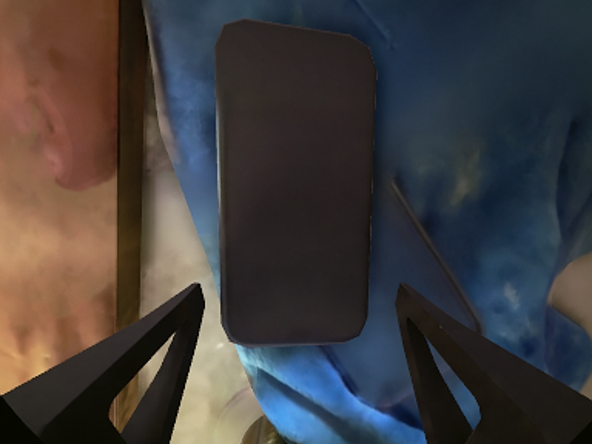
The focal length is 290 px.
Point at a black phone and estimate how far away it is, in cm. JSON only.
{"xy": [296, 178], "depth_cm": 14.1}
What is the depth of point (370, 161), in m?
0.144
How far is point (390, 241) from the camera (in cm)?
16.1
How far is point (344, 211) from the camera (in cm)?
14.5
